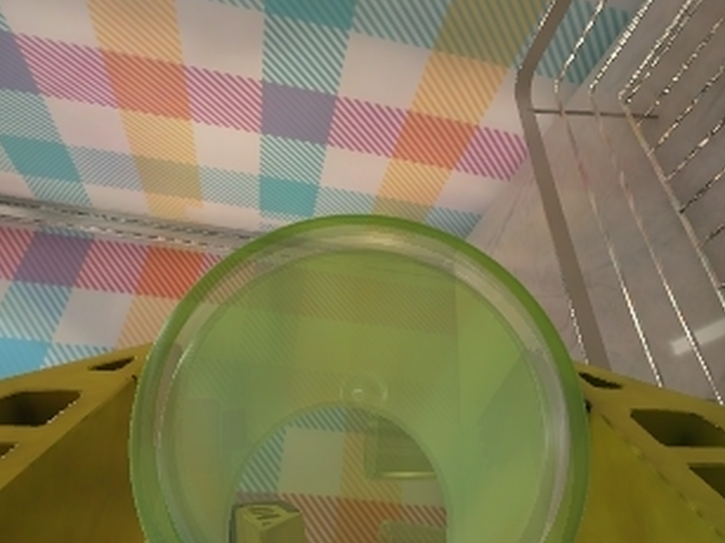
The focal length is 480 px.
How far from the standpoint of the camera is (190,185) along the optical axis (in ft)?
2.372

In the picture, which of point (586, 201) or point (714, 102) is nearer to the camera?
point (714, 102)

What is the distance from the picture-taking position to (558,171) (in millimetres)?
525

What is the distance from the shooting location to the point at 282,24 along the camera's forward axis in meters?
0.476

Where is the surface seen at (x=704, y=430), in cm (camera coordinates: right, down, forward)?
(4.8, 2.2, 6.8)

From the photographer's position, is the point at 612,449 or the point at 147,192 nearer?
the point at 612,449

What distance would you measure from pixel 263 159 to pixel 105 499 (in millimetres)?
629

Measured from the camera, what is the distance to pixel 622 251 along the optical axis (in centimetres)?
40.9

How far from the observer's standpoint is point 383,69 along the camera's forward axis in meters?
0.516

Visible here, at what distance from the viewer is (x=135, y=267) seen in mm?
790

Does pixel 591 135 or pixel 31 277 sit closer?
pixel 591 135

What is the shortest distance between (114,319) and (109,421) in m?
0.760

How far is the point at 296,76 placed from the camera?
0.533 metres

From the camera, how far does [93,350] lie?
2.374ft

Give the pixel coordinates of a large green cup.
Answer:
(461, 473)

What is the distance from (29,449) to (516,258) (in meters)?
0.594

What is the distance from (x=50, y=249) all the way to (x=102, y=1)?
0.457 metres

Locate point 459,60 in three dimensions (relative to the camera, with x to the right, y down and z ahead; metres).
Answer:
(0.104, -0.229, 0.499)
